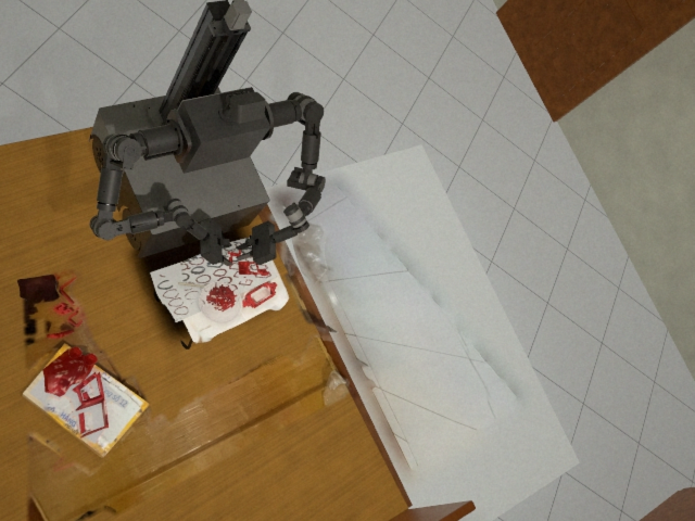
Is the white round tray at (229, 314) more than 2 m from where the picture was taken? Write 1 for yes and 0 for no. 1
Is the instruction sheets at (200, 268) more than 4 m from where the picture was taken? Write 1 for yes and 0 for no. 0
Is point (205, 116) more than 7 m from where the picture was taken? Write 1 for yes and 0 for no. 0
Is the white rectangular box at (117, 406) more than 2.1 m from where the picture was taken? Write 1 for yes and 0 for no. 1
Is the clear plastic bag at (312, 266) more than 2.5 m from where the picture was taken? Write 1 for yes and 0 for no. 1
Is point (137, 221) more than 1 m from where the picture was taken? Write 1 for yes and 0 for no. 1
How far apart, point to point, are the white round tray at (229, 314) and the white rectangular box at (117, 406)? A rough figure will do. roughly 0.6 m
